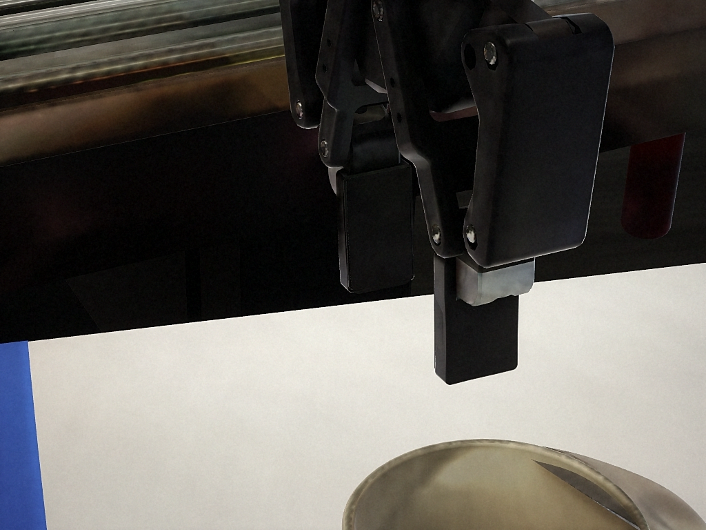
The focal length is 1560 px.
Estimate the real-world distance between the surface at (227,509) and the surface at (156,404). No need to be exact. approximately 7 centimeters
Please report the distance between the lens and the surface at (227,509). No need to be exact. approximately 58 centimeters
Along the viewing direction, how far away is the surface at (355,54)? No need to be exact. approximately 41 centimeters
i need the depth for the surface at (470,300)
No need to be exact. approximately 39 centimeters
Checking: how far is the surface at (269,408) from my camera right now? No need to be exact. approximately 64 centimeters
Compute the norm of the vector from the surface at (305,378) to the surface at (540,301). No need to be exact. approximately 13 centimeters
